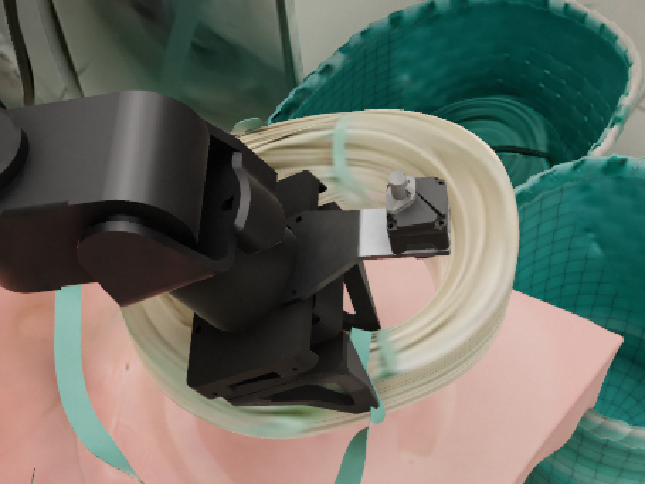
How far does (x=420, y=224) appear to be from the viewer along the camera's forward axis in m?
0.546

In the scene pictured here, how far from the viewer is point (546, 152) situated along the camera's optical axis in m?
1.246

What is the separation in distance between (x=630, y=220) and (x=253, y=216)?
0.547 m

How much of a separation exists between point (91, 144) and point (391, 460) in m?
0.346

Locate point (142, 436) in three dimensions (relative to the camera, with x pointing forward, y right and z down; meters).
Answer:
(0.816, -0.113, 0.122)

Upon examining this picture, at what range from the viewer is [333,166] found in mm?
732

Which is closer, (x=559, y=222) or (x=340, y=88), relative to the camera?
(x=559, y=222)

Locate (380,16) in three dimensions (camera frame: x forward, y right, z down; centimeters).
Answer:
(142.6, 6.3, -24.5)

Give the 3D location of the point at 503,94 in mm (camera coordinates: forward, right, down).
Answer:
(1317, 181, -147)

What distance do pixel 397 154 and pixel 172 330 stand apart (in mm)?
162

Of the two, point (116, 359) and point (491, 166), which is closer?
point (491, 166)

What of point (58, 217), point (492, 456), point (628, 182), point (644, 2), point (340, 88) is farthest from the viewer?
point (644, 2)

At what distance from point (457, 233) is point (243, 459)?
216 millimetres

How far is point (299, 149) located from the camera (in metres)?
0.728

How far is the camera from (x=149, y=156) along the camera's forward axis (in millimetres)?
527

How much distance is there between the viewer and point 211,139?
570 mm

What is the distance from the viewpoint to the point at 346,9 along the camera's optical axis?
1.435 meters

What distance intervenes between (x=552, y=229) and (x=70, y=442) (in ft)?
1.402

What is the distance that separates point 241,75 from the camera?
1.205 meters

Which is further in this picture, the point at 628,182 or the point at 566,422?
the point at 628,182

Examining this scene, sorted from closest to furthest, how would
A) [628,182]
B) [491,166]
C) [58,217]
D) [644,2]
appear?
[58,217] → [491,166] → [628,182] → [644,2]

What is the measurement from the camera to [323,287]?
23.36 inches

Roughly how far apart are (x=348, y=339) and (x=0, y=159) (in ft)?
0.577
